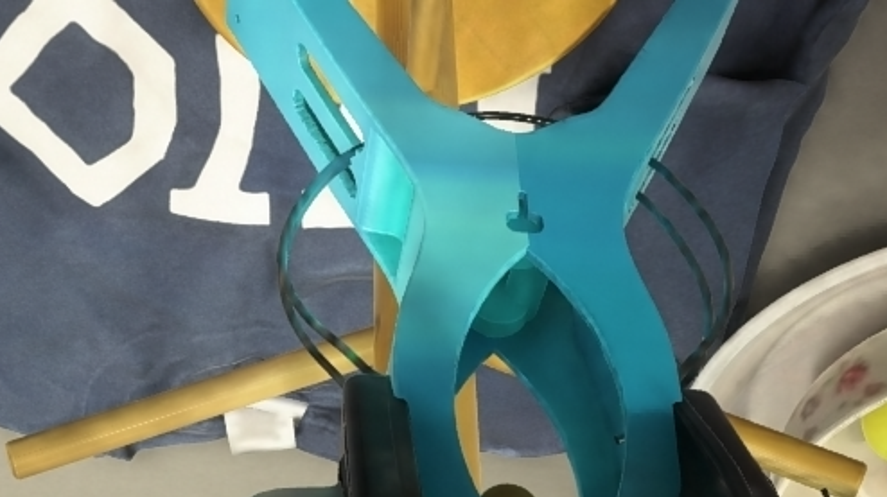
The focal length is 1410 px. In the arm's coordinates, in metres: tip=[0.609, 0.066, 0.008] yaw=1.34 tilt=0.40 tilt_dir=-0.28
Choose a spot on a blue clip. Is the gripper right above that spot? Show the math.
Blue clip: at (415, 198)
Where the gripper would land: (505, 328)
Gap right in the image ≈ -0.013 m
Gap up in the image ≈ 0.017 m
Image right, in the arm's axes = (cos(yaw), sin(yaw)) = (cos(1.34), sin(1.34)) = (0.229, 0.973)
Image up, in the arm's axes = (-sin(yaw), cos(yaw)) = (-0.973, 0.229)
Move = gap right * image right + gap up * image up = -0.013 * (0.229, 0.973) + 0.017 * (-0.973, 0.229) = (-0.020, -0.009) m
Target = tip + move = (0.609, 0.066) + (-0.020, -0.009) = (0.589, 0.057) m
Distance to move = sqrt((-0.020)^2 + (-0.009)^2) = 0.022 m
Lined up (within 0.02 m)? 0.022 >= 0.02, so no
